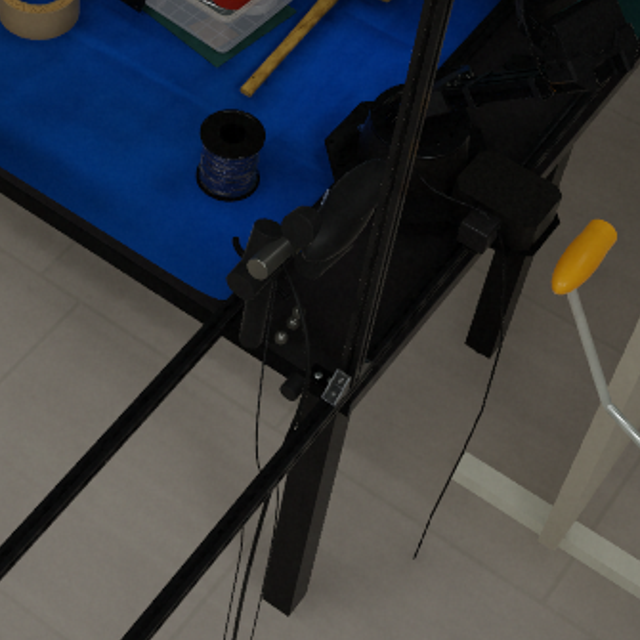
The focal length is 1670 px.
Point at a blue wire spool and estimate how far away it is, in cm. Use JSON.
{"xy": [241, 157], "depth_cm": 202.1}
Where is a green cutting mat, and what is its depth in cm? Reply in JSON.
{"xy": [211, 56], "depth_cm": 224.0}
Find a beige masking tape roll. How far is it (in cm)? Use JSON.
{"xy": [14, 10], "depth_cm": 221.7}
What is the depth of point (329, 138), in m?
2.12
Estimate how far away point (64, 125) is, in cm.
215.5
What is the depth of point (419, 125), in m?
1.57
